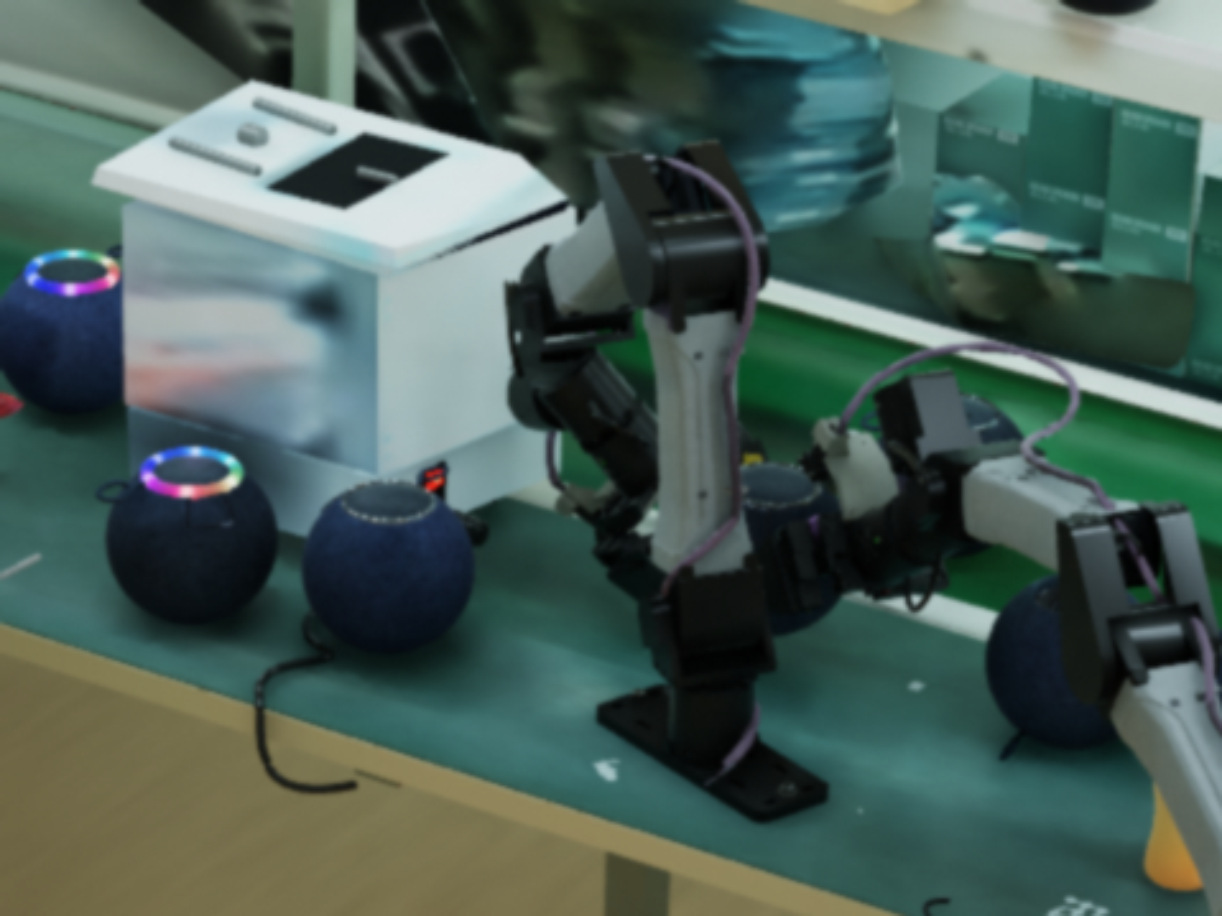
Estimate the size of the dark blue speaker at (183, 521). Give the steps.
Real span: about 13.4 cm
Edge pixels: (151, 456), (230, 614)
Span in the image = sqrt((230 - 151)^2 + (614 - 456)^2) = 177 px
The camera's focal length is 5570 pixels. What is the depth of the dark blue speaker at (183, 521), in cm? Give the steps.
Depth = focal length * real span / span in the image = 5570 * 13.4 / 177 = 421.7 cm
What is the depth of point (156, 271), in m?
4.311
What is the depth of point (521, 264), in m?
4.313
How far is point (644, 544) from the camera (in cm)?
418.4
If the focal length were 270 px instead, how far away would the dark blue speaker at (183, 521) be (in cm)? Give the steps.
Depth = focal length * real span / span in the image = 270 * 13.4 / 177 = 20.4 cm
